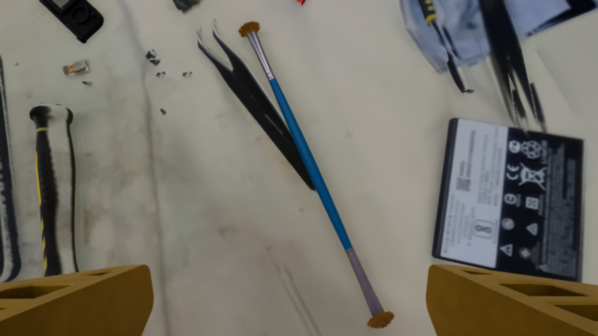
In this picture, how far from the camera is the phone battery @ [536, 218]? 13.4 centimetres.
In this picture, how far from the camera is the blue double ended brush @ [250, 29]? 15.5 centimetres.
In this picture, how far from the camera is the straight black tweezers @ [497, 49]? 14.8 centimetres.
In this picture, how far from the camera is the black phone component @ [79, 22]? 16.7 centimetres.
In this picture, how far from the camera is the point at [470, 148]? 14.1 centimetres.
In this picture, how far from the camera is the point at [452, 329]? 6.8 centimetres.
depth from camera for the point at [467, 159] 14.0 centimetres.
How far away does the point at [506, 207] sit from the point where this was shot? 13.5 centimetres.
